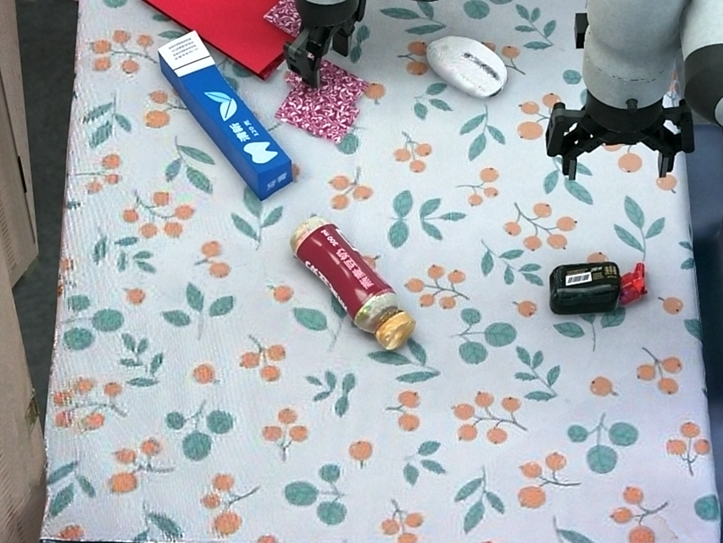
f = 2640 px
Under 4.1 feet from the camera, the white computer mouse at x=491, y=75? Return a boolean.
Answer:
false
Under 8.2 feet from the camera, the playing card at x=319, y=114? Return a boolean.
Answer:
false
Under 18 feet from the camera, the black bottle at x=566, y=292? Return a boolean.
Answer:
true
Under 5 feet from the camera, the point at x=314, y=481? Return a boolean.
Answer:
false
